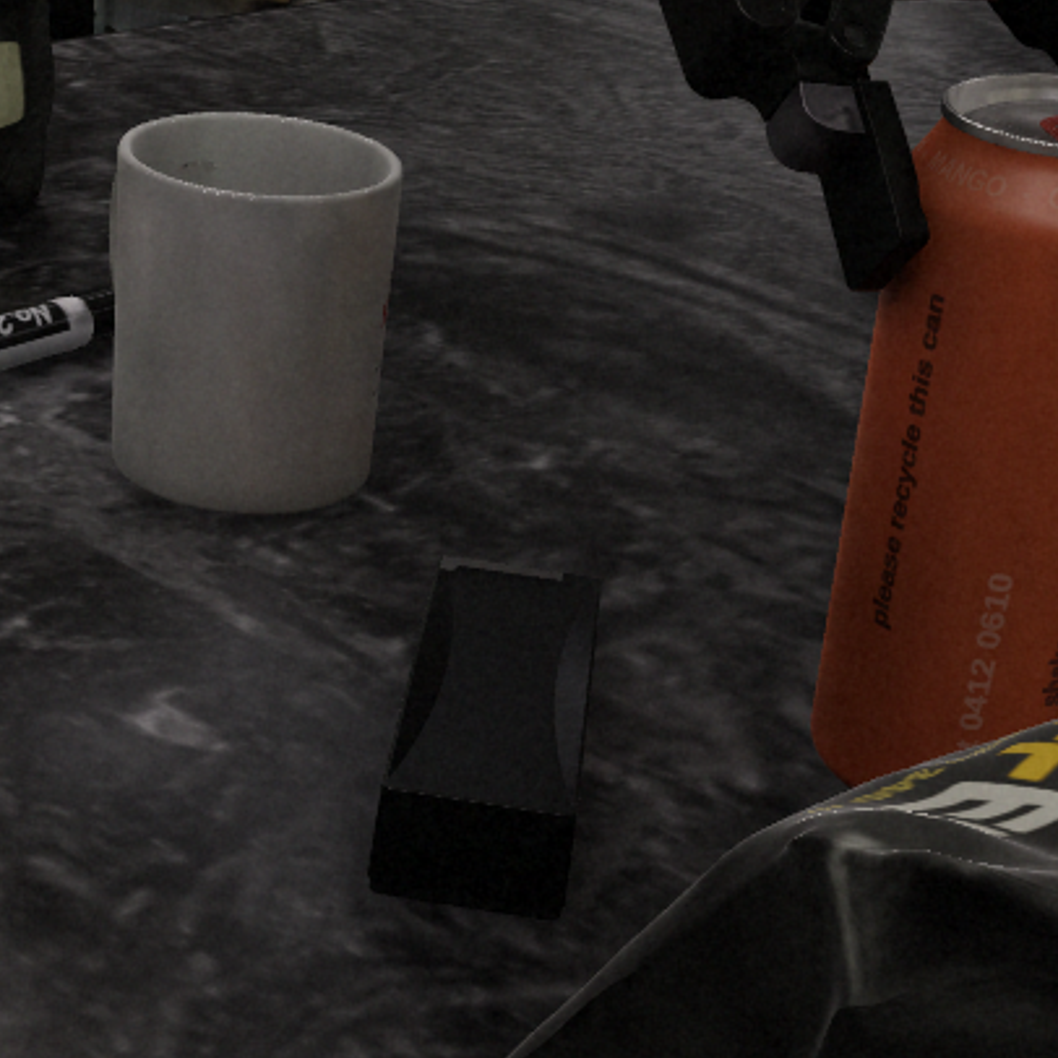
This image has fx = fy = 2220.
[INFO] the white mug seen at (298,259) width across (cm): 8
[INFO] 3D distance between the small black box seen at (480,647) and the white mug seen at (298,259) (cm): 14
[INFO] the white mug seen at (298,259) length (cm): 12
